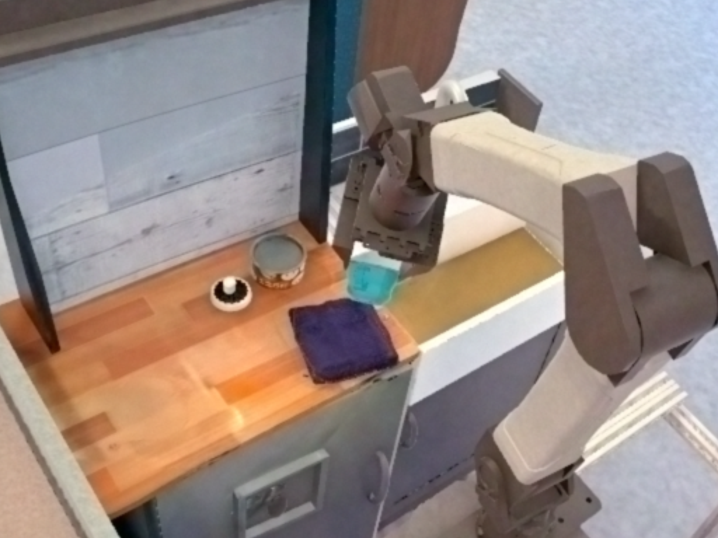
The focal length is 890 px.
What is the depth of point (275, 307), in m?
1.033
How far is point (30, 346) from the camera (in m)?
0.941
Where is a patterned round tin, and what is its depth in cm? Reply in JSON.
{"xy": [283, 250], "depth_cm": 105.9}
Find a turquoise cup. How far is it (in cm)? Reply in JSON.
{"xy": [365, 289], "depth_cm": 93.9}
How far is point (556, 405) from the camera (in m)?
0.681
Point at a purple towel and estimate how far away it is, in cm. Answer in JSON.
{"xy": [344, 335], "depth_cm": 101.3}
